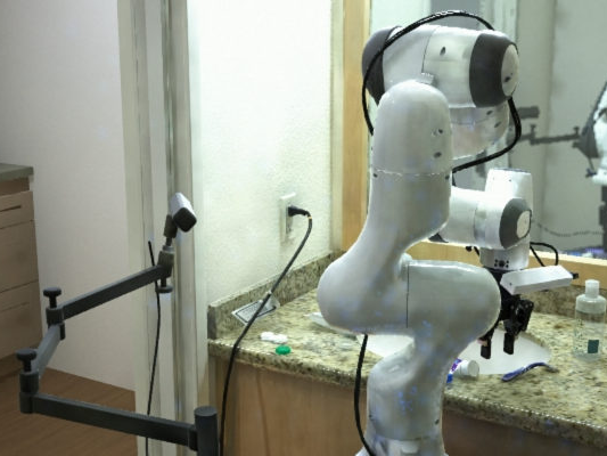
how far away is the point at (330, 163) from the clear bottle at (585, 310)
Give it in meters. Tell me briefly. Roughly 0.80 m.
How much distance separates the camera from the power cord at (303, 212), in meters? Answer in a sentence. It's about 2.13 m away.
Could you estimate how far the point at (285, 114) is from the camera, in meters? Answer in a sentence. It's about 2.11 m away.
Estimate depth: the point at (519, 371). Give it in meters. Tell me briefly. 1.73 m, roughly.
Does the camera see the point at (577, 426) from a shorter distance than the point at (185, 417)? yes
Of the point at (330, 163) and the clear bottle at (585, 310), is the latter farther from the camera? no
Which is the closer of the two, the point at (358, 62) or the point at (464, 338)? Tell me briefly. Looks like the point at (464, 338).
